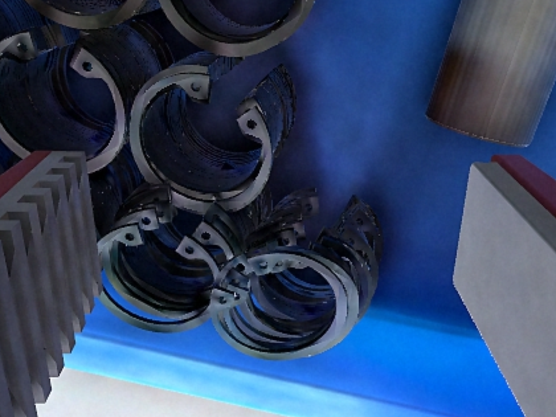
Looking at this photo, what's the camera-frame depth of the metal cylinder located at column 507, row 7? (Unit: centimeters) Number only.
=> 13.5
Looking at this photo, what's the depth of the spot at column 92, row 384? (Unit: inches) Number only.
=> 7.9
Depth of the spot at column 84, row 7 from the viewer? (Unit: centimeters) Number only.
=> 14.2
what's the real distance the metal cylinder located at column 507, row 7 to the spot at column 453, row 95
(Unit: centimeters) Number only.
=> 2.4
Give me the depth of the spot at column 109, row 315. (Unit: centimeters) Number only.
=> 16.2
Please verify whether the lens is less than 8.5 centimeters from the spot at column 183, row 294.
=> Nope.
